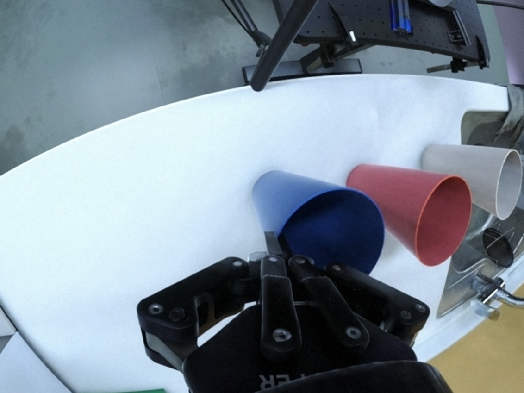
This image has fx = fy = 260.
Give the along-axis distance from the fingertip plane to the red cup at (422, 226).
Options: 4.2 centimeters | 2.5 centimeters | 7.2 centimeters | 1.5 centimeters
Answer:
7.2 centimeters
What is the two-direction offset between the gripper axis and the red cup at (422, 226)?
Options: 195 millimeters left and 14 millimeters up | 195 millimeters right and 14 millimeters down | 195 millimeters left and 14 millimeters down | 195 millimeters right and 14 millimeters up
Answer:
195 millimeters right and 14 millimeters down
